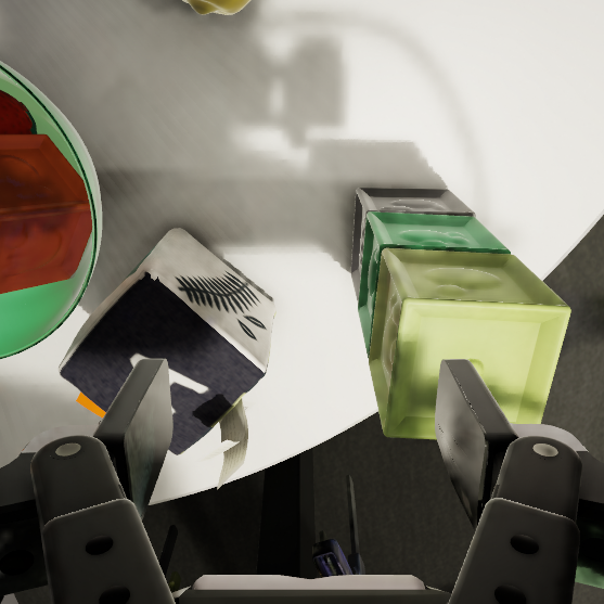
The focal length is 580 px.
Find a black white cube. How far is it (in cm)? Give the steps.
Pixel: (141, 317)
Edge pixels: (105, 300), (249, 390)
Size in pixels = sqrt((249 - 105)**2 + (390 - 300)**2) = 170 px
True size ~ 8.3 cm
Distance from the camera = focal length * true size / size in pixels = 580 * 8.3 / 170 = 28.3 cm
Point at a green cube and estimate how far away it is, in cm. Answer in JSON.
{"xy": [448, 234], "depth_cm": 26.0}
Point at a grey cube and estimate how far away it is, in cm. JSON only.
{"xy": [441, 204], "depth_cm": 31.2}
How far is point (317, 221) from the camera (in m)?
0.339
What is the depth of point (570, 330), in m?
1.204
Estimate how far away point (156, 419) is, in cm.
12.9
